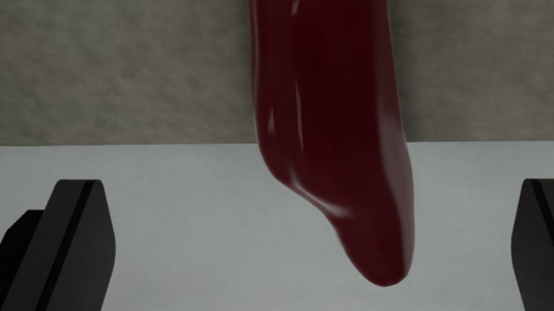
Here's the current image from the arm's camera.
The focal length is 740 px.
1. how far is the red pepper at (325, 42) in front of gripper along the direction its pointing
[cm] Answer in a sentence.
In the pointing direction, the distance still to close between the jaws and the red pepper at (325, 42) is 5.1 cm.
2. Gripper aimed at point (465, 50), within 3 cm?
No.
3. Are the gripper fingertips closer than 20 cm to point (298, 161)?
Yes.
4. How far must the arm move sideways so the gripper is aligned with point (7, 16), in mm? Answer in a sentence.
The left/right gap between the gripper fingers and point (7, 16) measures 92 mm left.
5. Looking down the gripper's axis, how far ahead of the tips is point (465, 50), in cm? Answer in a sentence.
The along-axis distance from the fingertips to point (465, 50) works out to 8.8 cm.
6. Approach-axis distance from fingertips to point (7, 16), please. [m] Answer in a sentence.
The approach-axis offset between the TCP and point (7, 16) is 0.088 m.
